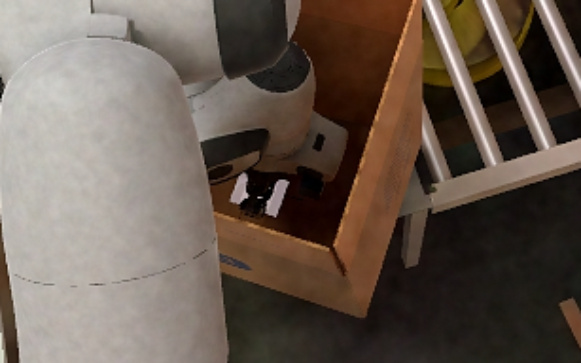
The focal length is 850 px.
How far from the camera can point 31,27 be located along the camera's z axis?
433 mm

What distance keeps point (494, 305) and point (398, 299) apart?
175mm

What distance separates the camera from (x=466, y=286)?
1.635 m

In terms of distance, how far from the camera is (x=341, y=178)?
1211 millimetres

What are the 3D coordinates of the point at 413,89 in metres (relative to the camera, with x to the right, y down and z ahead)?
(0.134, -0.101, 0.945)

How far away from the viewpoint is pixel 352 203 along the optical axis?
2.438 feet

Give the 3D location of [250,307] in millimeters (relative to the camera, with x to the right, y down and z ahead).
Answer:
(-79, 244, 1664)

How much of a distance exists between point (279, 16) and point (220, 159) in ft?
1.290

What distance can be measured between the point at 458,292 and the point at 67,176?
52.55 inches

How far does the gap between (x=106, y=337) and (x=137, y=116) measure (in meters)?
0.106

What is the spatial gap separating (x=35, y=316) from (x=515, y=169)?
2.962 feet

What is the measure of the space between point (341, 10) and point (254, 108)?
0.151 m

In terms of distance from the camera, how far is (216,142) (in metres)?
0.831

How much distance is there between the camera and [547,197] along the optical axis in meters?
1.665

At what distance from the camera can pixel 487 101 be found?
1535 millimetres

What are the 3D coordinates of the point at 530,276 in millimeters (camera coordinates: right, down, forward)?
(442, 176, 1628)

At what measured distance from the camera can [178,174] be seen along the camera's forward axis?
0.405 metres

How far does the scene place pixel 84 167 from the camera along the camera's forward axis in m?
0.381
